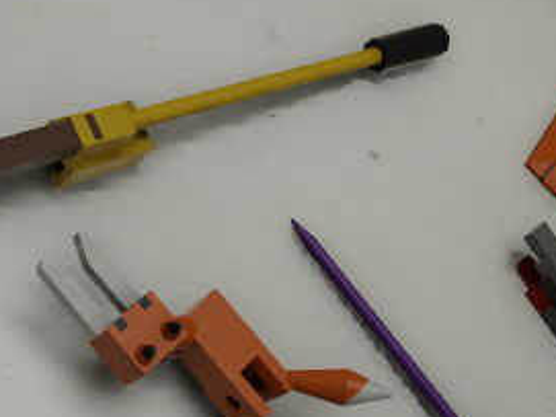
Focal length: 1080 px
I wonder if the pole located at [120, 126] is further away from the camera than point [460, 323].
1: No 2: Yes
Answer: 1
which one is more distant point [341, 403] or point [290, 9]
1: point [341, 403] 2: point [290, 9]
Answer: 2
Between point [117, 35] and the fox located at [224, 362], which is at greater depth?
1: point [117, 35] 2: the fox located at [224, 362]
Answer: 1
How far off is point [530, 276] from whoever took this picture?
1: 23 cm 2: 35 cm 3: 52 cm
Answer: 3
